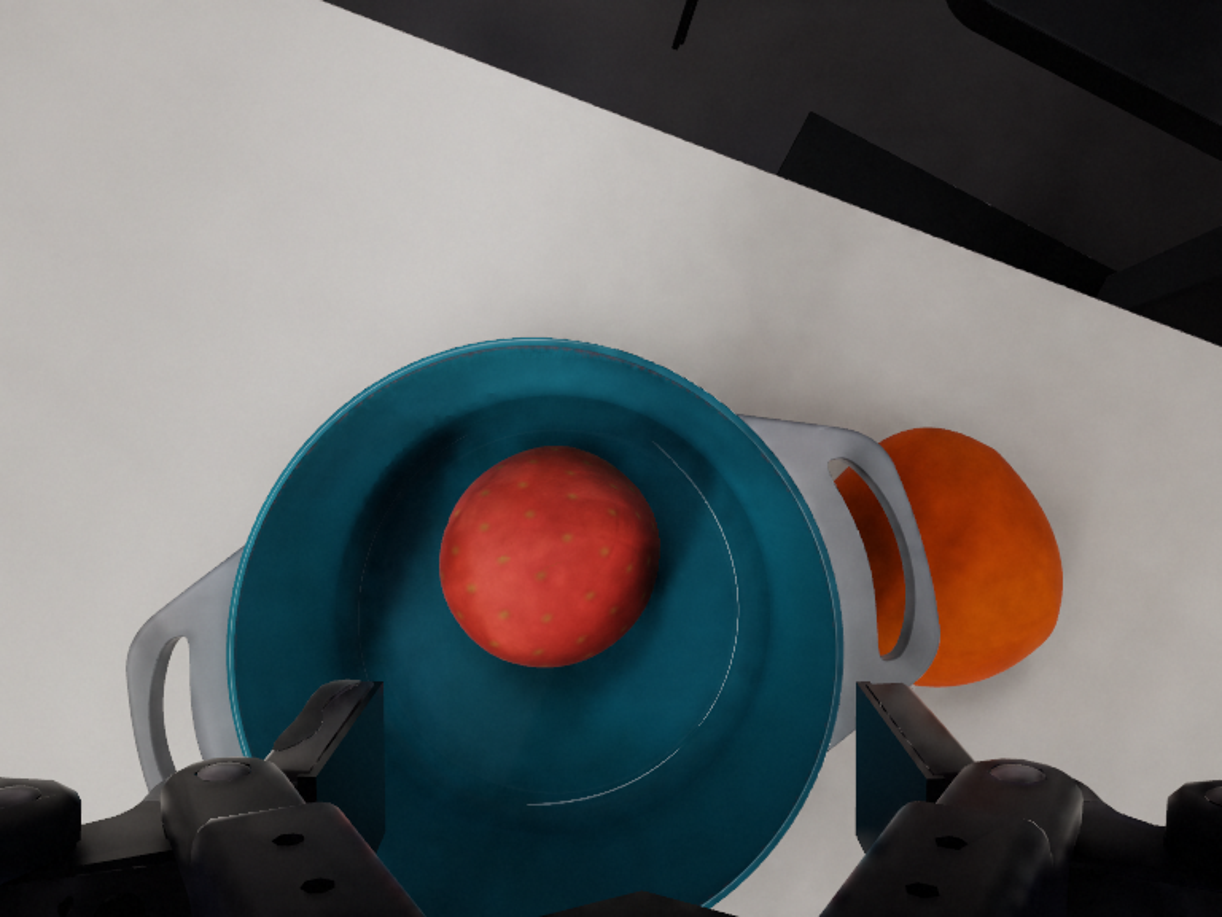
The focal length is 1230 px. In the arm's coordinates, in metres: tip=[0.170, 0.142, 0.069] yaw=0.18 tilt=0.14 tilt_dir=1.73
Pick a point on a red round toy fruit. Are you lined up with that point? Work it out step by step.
Red round toy fruit: at (576, 527)
Spot straight below the gripper: (613, 637)
Error right in the picture ≈ -0.008 m
Error up in the picture ≈ 0.027 m
Picture right, in the arm's axes = (cos(yaw), sin(yaw)) = (cos(0.18), sin(0.18)) = (0.984, 0.179)
Picture up, in the arm's axes = (-sin(yaw), cos(yaw)) = (-0.179, 0.984)
Move = error right × picture right + error up × picture up = -0.008 × (0.984, 0.179) + 0.027 × (-0.179, 0.984) = (-0.013, 0.025) m
Target = tip + move = (0.170, 0.142) + (-0.013, 0.025) = (0.157, 0.167) m
Distance to move = √((-0.013)² + 0.025²) = 0.028 m
Lined up (within 0.02 m)? 0.028 ≥ 0.02, so no
